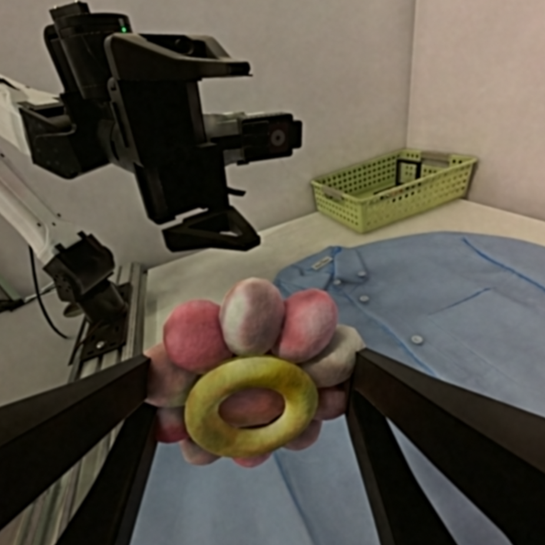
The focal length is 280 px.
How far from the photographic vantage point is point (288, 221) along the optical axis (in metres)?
0.726

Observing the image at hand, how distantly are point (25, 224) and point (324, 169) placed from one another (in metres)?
0.627

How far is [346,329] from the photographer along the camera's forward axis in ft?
0.267

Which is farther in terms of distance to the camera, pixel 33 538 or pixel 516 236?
pixel 516 236

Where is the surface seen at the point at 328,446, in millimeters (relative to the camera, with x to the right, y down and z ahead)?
(52, 167, 274)

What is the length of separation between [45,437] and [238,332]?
3.8 centimetres

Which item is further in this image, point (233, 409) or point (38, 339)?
point (38, 339)

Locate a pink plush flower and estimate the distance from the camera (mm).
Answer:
(230, 381), 65 mm

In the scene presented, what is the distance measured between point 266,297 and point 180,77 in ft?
0.442

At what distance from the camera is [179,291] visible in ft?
1.803

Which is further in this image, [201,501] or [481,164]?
[481,164]

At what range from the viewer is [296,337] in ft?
0.225

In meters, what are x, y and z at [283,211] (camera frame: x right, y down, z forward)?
(0.025, -0.162, 0.736)

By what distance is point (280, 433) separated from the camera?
76 millimetres

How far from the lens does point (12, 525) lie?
0.821 ft

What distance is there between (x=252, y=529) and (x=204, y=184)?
0.284 m

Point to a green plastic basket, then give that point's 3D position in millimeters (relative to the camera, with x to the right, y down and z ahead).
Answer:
(362, 218), at (179, -110, 577)

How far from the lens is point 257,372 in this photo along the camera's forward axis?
65 mm

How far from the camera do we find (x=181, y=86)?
7.91 inches
